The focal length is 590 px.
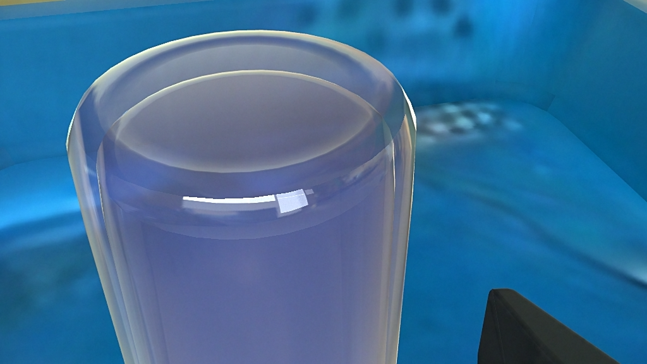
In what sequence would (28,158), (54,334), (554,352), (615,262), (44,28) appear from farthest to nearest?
(28,158)
(44,28)
(615,262)
(54,334)
(554,352)

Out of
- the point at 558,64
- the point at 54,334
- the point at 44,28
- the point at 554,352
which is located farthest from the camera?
the point at 558,64

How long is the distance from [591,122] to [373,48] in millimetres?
131

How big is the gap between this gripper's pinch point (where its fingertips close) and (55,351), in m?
0.172

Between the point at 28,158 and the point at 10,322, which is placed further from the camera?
the point at 28,158

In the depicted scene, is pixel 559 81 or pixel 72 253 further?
pixel 559 81

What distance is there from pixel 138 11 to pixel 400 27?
0.146 meters

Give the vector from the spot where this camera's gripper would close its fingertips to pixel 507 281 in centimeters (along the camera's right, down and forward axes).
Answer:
(9.1, 2.3, 17.0)

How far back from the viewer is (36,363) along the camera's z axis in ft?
0.716

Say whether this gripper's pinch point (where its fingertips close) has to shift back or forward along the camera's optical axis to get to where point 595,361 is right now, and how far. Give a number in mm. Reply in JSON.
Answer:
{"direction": "back", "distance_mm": 26}

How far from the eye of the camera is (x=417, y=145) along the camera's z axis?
1.089 feet

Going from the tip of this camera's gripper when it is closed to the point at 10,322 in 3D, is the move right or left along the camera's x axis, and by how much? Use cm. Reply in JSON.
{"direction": "left", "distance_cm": 11.0}

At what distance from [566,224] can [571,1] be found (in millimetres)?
142

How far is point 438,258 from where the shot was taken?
26.2cm

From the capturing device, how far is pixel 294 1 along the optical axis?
0.324m

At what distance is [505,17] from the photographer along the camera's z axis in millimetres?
359

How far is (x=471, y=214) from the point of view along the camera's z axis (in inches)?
11.23

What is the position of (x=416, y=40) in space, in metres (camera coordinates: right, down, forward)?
(0.055, -0.084, 0.351)

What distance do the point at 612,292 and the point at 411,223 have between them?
0.090 meters

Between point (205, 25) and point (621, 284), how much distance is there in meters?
0.237

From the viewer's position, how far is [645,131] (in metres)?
0.300

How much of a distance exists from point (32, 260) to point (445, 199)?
193 millimetres

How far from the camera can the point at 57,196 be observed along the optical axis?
295 mm

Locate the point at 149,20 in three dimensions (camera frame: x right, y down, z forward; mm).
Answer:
(-91, -84, 308)

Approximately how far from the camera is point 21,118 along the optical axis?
31.2 centimetres

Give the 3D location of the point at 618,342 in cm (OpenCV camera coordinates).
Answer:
(11.3, 6.2, 22.7)

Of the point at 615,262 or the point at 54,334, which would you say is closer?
the point at 54,334
